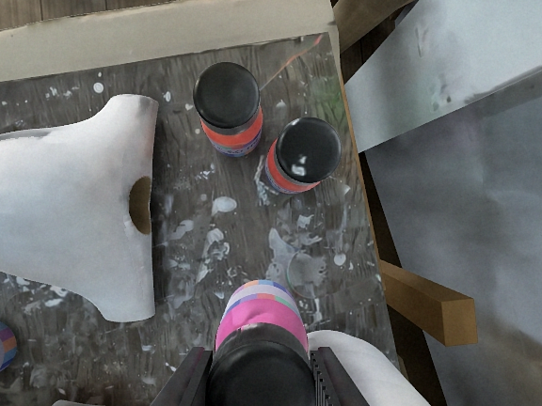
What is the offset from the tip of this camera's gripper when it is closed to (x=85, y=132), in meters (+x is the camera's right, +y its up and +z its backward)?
(-0.105, 0.102, -0.074)

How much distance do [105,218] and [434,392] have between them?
3.891 feet

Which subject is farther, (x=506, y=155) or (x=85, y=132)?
(x=506, y=155)

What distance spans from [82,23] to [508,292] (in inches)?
28.50

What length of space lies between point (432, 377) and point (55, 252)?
117.0 centimetres

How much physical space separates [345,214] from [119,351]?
203mm

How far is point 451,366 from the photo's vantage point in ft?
2.949

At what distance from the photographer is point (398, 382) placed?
17.1 cm

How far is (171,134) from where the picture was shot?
0.244 m

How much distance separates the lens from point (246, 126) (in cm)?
17.4

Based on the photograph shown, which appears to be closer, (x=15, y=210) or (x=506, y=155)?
(x=15, y=210)

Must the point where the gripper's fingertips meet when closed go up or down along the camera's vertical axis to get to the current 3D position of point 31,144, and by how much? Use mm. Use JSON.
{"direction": "up", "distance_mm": 93}

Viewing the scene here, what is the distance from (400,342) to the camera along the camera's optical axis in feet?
3.309

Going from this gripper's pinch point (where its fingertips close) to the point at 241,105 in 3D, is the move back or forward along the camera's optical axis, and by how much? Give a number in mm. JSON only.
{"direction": "forward", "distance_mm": 54}

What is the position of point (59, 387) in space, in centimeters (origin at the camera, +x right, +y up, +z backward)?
(-16.0, -14.0, -23.8)

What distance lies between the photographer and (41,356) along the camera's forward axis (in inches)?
9.33

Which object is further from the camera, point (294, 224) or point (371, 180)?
point (371, 180)

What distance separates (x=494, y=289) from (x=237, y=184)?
0.598 meters

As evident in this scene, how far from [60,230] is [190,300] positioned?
11.0 centimetres

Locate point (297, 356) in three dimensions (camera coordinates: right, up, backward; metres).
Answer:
(0.008, -0.047, -0.098)

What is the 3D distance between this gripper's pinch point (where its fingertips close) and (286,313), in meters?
0.029

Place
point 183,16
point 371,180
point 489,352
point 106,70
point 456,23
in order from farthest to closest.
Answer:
point 371,180, point 489,352, point 456,23, point 183,16, point 106,70

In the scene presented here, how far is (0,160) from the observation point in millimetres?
166

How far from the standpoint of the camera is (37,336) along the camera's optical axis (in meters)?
0.237

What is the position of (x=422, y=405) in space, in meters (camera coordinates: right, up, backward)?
(0.071, -0.095, -0.152)

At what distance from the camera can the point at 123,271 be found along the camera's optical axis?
19.1cm

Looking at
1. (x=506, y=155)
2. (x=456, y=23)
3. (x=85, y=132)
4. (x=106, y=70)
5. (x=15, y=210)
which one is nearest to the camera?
(x=15, y=210)
